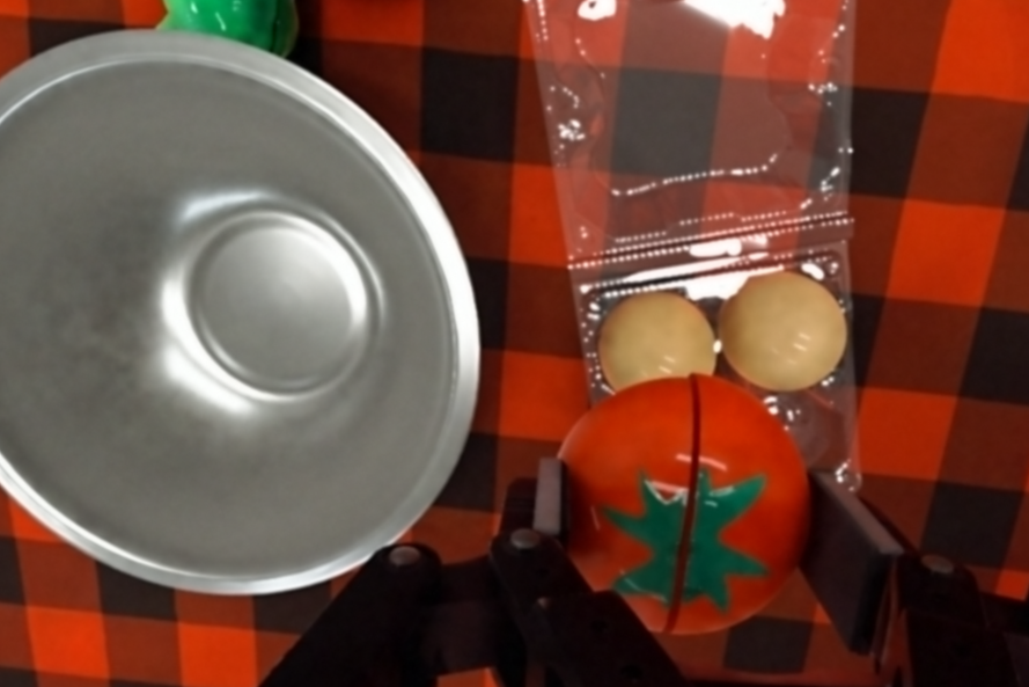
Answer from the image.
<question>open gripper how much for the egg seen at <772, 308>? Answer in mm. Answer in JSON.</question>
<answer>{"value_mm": 45}</answer>
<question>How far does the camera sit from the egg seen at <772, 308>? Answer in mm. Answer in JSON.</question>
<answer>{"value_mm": 249}</answer>
